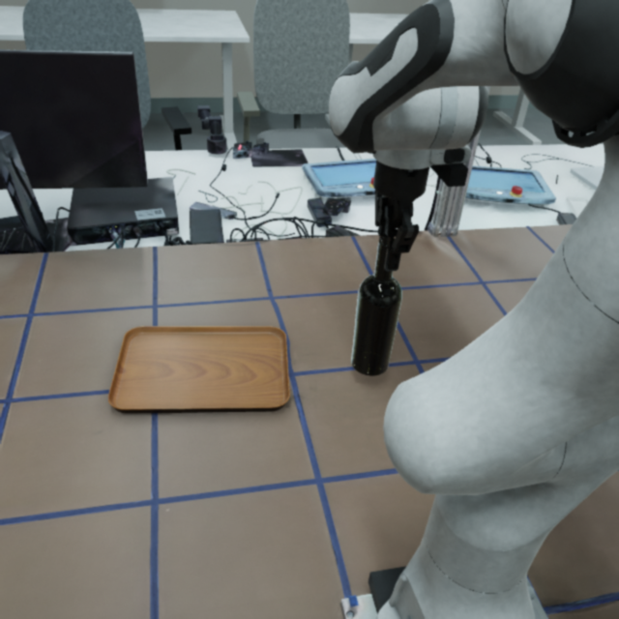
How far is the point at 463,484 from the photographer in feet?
1.58

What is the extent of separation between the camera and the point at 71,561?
2.606 ft

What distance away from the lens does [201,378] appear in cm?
107.9

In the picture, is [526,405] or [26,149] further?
[26,149]

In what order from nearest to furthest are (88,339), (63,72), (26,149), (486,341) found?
(486,341) → (88,339) → (63,72) → (26,149)

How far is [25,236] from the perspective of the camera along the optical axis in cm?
152.5

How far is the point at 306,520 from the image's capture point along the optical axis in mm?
863

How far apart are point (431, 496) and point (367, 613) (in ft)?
0.72

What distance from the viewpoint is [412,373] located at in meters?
1.13

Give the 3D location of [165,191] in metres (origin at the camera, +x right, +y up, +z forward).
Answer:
(-0.407, 0.333, 1.725)

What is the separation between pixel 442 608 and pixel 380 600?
0.400ft

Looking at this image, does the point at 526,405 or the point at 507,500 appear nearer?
the point at 526,405

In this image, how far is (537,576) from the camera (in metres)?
0.81

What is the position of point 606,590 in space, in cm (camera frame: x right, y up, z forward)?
(39.3, -37.1, 80.4)

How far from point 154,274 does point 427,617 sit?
930 millimetres

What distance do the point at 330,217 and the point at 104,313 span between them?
738 millimetres

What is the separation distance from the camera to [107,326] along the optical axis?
118.6cm
